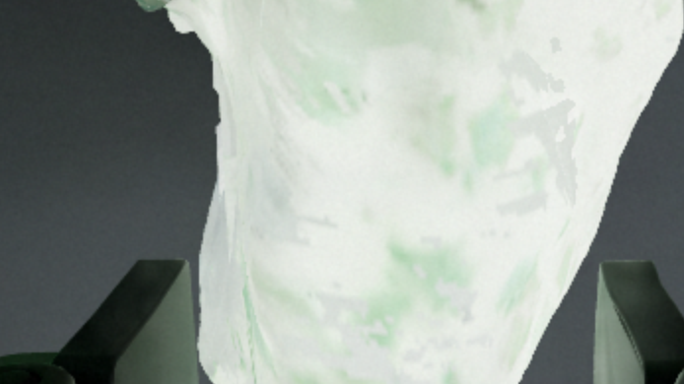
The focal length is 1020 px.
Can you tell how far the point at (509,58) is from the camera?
6.9 inches.

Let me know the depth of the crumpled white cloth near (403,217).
6.9 inches.

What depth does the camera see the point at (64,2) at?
14.2 inches.

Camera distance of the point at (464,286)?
7.1 inches.

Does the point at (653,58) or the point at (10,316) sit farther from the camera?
The point at (10,316).

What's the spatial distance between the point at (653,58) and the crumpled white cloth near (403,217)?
2.8 inches.

